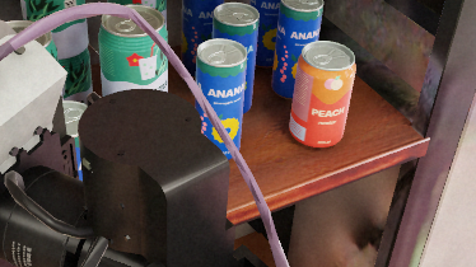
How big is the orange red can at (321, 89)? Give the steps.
True size ≈ 12.3 cm
Endpoints: (311, 147), (331, 41)
Size in the image = √((331 − 311)² + (147 − 41)²) = 108 px
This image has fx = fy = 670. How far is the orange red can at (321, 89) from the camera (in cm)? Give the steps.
Depth = focal length × true size / size in the image = 670 × 12.3 / 108 = 76.3 cm
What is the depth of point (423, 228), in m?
0.95
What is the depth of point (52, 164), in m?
0.40
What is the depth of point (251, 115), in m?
0.82
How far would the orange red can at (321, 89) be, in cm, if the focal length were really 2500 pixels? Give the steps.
Depth = focal length × true size / size in the image = 2500 × 12.3 / 108 = 284.7 cm
